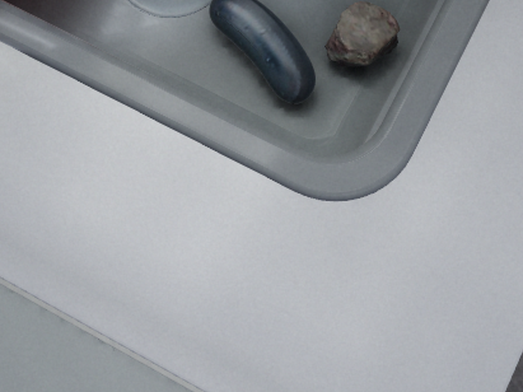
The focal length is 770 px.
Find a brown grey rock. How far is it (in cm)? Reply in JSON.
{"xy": [370, 40], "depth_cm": 37.1}
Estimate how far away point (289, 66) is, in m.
0.367
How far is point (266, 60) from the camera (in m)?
0.371
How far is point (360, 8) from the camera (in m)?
0.377
